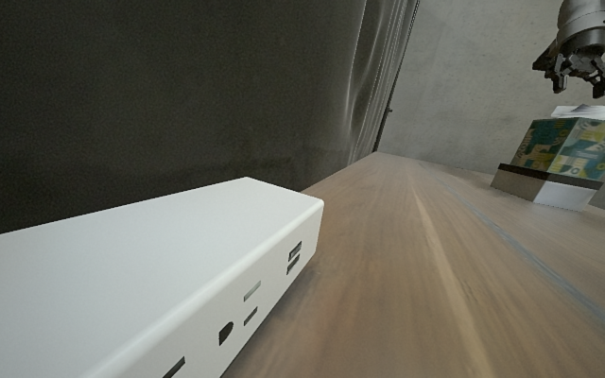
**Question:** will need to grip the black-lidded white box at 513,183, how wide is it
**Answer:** 0.062 m

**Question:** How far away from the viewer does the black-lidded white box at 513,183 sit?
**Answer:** 0.557 m

